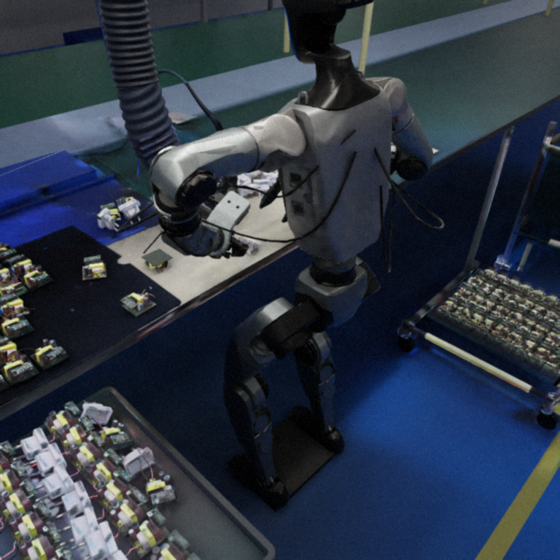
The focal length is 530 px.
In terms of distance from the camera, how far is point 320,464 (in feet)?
5.101

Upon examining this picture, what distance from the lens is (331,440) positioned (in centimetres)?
157.4

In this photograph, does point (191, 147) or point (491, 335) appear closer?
point (191, 147)

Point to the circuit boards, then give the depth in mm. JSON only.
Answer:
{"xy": [518, 314], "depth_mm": 1911}

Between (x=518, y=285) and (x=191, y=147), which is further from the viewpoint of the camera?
(x=518, y=285)

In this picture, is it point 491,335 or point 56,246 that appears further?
point 491,335

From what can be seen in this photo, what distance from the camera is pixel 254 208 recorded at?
1.280 metres

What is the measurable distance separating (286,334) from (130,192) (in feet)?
1.879

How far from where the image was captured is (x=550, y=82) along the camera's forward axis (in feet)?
7.195

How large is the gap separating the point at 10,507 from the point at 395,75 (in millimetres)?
2035

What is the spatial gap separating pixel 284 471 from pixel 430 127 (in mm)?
1170

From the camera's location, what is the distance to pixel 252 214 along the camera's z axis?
4.136 ft

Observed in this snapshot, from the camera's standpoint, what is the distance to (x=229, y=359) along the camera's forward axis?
1.219m

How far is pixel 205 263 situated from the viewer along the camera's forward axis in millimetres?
1095

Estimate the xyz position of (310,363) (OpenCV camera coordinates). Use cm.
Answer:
(8.1, 22.3, 142.8)

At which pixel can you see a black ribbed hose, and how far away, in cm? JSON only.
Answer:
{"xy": [151, 112], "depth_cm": 104.6}

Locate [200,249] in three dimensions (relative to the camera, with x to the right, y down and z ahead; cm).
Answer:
(-12.8, -4.9, 86.5)

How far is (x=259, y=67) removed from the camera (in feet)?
7.235

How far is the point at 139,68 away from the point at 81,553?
81.8cm
